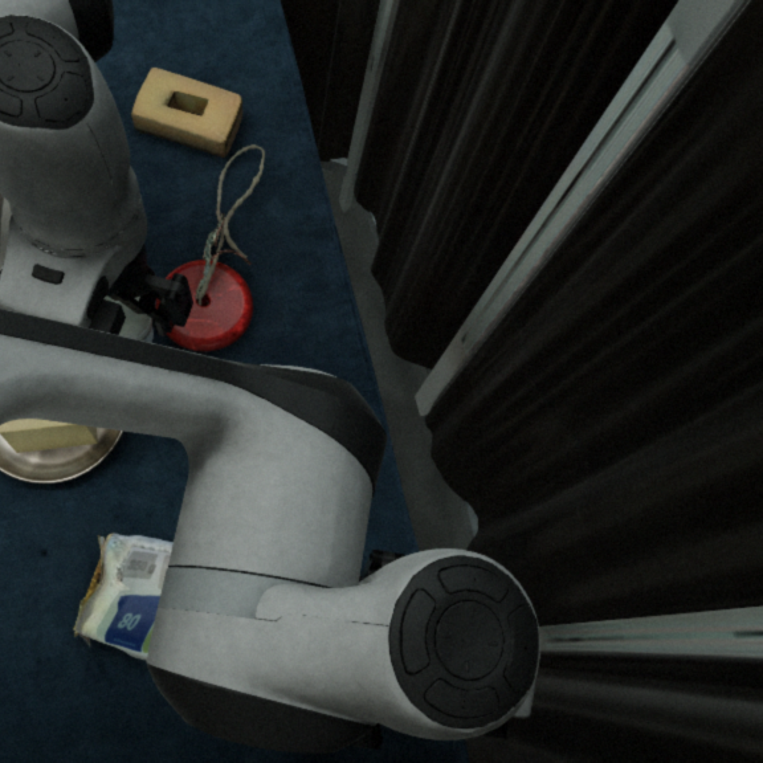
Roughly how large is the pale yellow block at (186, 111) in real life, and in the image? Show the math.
Physical size ~ 11.2 cm
Endpoints: (136, 96), (238, 128)
Size in the image = sqrt((238 - 136)**2 + (128 - 96)**2) = 107 px
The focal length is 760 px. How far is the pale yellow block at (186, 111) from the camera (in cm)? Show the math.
Distance = focal length * physical size / size in the image = 760 * 11.2 / 107 = 79.6 cm
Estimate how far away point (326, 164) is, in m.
1.609
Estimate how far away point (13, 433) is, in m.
0.657
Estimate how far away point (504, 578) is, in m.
0.333
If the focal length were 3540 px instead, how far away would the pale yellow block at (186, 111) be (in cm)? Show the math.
Distance = focal length * physical size / size in the image = 3540 * 11.2 / 107 = 370.5 cm
